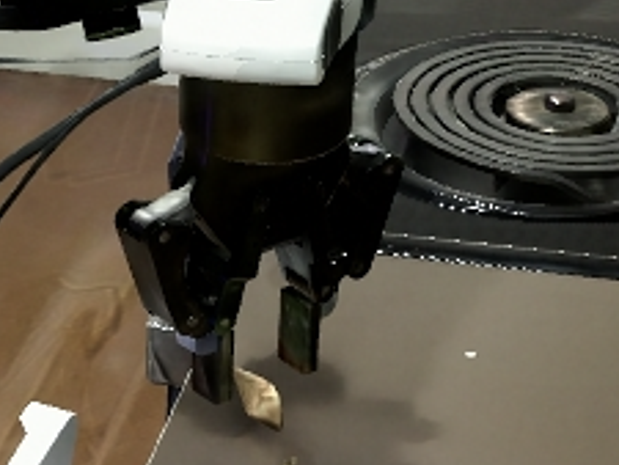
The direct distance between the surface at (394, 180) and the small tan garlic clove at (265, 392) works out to 11 cm.
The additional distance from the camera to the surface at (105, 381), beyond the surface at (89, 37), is 184 cm.
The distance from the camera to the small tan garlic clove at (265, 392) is 109 cm.
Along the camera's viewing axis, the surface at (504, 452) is 109 cm out.
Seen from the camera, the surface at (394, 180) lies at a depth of 108 cm.
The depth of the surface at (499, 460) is 108 cm.
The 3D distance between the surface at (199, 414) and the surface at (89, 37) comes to 18 cm.
